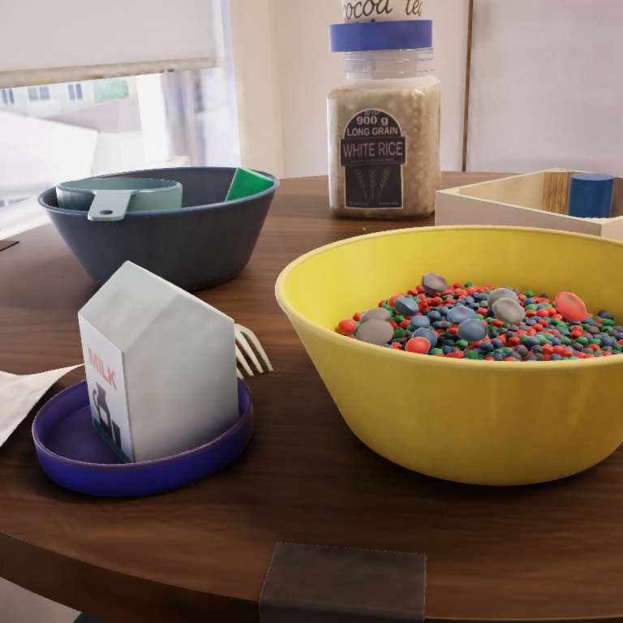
Q1. The dark blue dish located at (73,436) — depth?
A1. 0.315 m.

Q2. Which is closer to the camera if you compare the jar located at (393,173) and the container located at (182,367)?
A2. The container.

Q3. Distance between the container located at (182,367) and the surface at (43,329) please
A3. 0.203 m.

Q4. If I'm looking through this camera, how far away is the surface at (520,509)?
A4. 0.258 m.

